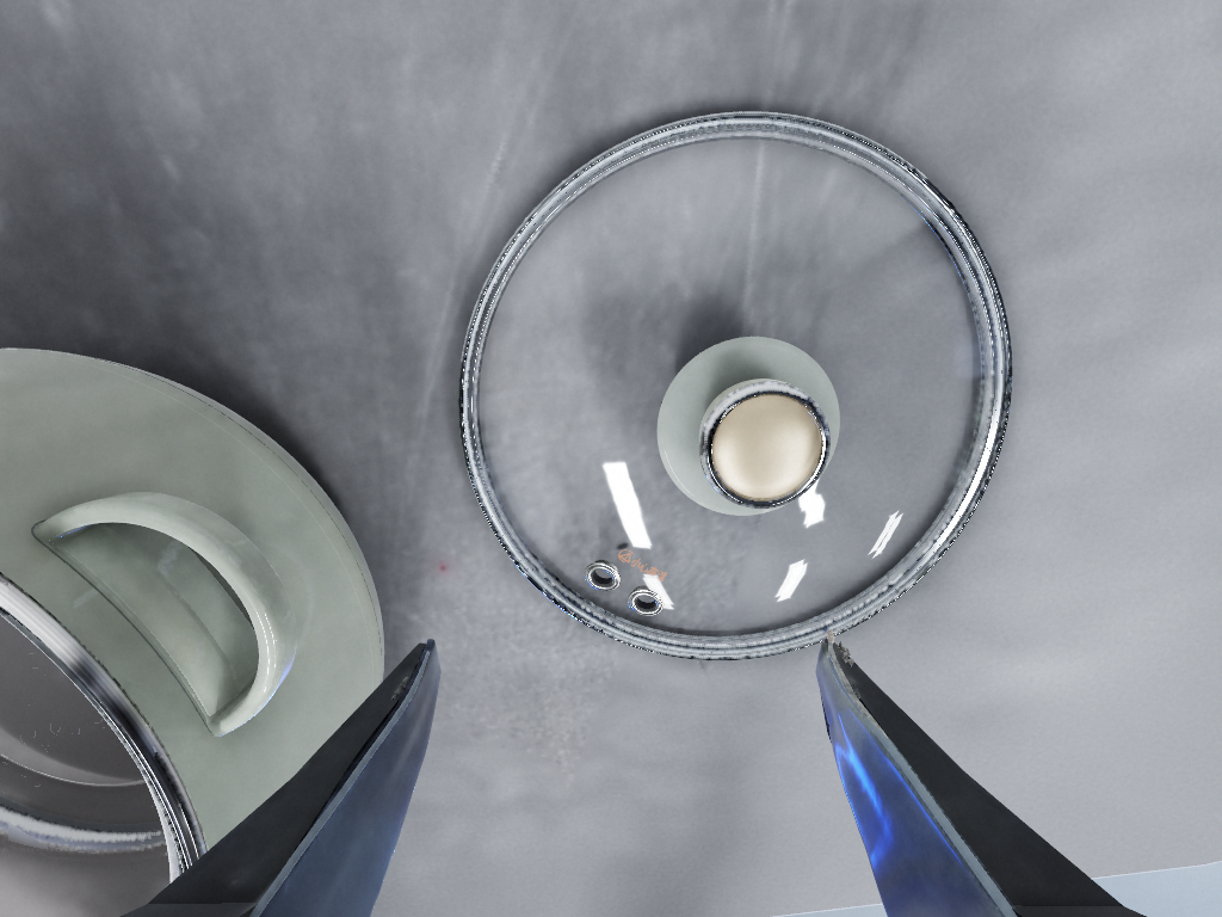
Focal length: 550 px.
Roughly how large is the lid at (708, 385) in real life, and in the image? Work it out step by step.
Actual size ≈ 23.3 cm
Edges: (458, 385), (1011, 385)
Size in the image = 1011 − 458 = 553 px
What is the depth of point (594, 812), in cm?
31.0
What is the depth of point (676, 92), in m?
0.218
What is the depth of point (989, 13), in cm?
21.1
